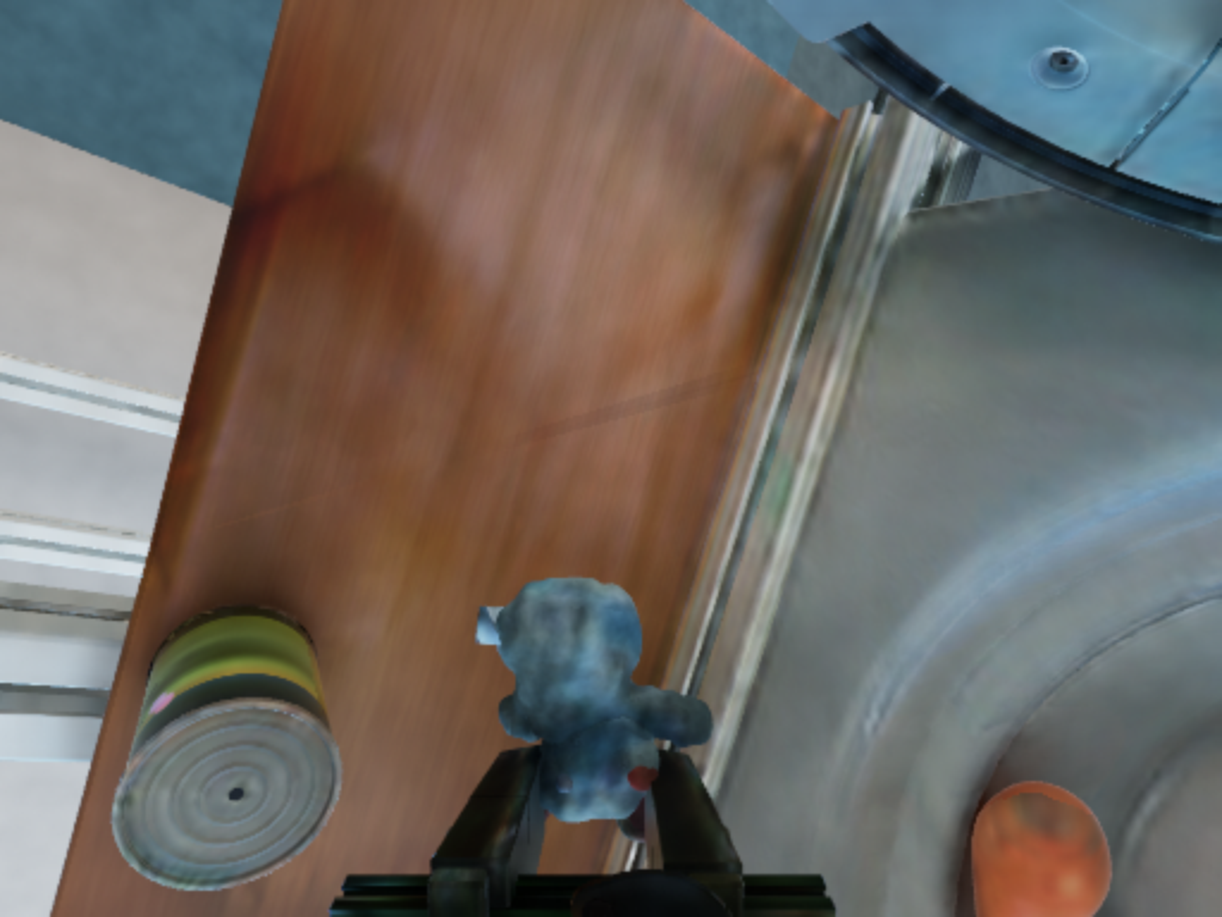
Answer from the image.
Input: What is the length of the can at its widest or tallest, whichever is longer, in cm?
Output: I make the can about 6.8 cm.
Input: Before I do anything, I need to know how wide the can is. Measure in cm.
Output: My estimate is 4.4 cm.
